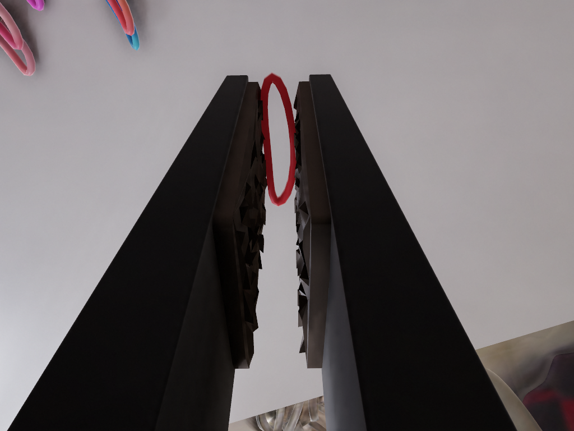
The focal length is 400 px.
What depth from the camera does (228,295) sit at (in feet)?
0.142

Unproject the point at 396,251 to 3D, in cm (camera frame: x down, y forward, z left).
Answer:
(0.3, 3.3, -0.9)

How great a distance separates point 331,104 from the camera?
0.062 meters

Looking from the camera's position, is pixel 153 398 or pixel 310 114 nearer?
pixel 153 398

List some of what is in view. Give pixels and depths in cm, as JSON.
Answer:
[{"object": "loose red rubber band", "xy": [267, 154], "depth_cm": 7.9}]

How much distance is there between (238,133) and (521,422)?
27.33 inches

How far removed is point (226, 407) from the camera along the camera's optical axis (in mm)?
45

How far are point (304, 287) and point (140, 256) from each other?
20 millimetres

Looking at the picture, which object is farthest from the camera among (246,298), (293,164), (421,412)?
(293,164)

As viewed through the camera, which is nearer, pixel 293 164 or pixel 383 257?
pixel 383 257

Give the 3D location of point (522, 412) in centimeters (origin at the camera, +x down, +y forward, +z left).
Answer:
(28.9, 58.4, -34.7)

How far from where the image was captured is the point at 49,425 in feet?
0.071

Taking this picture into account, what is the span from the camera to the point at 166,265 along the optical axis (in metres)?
0.032

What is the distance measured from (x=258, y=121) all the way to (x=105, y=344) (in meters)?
0.048

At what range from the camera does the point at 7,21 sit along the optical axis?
118mm

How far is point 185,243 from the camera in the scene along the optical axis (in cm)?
3.4

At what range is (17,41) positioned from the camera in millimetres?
122
